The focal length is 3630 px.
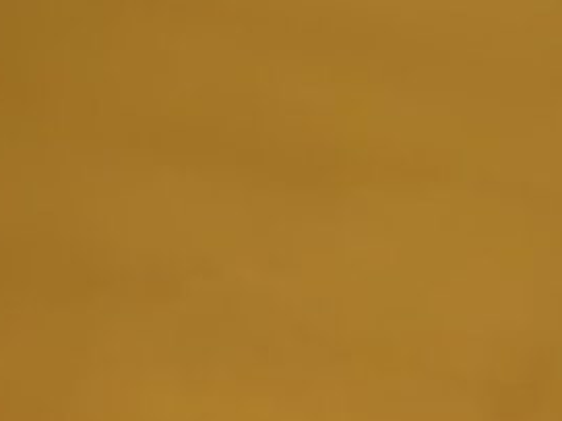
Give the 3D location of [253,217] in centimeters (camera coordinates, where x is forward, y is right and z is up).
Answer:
(42.4, -0.3, -0.1)

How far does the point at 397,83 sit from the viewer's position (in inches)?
16.76

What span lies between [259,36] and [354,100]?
1.4cm

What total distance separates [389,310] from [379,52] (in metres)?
0.032

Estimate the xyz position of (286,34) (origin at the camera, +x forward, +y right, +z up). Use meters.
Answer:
(0.430, 0.001, 0.021)

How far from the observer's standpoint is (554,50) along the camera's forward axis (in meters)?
0.423

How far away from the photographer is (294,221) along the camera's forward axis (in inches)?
16.63

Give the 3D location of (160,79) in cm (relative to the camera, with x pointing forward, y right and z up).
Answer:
(43.1, -1.4, 1.6)

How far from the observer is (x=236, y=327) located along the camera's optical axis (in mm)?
420

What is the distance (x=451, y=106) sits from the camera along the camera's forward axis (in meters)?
0.423

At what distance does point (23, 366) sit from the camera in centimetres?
42.3

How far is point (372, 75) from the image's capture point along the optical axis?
16.79 inches

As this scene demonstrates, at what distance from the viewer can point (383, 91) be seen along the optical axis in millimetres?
426

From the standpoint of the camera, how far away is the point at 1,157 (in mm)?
432
